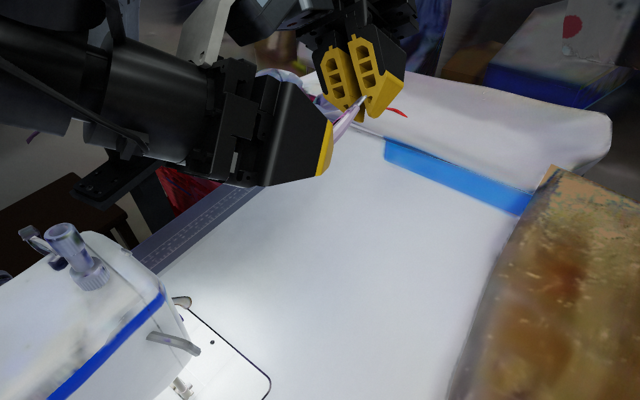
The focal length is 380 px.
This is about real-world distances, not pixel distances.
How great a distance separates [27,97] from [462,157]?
644 mm

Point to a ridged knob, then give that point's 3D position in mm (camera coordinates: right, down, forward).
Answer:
[66, 245], at (-145, 26, 217)

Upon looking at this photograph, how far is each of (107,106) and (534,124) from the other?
0.829 m

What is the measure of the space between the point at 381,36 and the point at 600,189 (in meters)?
0.500

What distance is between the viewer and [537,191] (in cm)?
59.1

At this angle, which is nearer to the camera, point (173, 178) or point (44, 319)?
point (44, 319)

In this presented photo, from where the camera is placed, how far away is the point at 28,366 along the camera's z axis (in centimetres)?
21.2

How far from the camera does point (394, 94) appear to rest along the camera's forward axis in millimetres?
322

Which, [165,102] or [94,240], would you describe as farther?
[94,240]

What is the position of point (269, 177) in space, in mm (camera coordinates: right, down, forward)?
(-28, -12, 211)

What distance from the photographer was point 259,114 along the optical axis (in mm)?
207

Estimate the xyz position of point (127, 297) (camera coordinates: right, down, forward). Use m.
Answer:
(-0.123, 0.062, 0.241)

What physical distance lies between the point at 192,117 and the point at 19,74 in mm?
70

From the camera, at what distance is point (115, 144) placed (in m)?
0.188

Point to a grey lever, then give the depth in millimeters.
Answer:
(159,339), 263 millimeters

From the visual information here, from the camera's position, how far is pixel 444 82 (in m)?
0.870

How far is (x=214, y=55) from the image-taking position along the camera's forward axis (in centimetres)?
19.7

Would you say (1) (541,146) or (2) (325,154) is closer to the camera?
(2) (325,154)

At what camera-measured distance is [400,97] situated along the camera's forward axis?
89.3cm
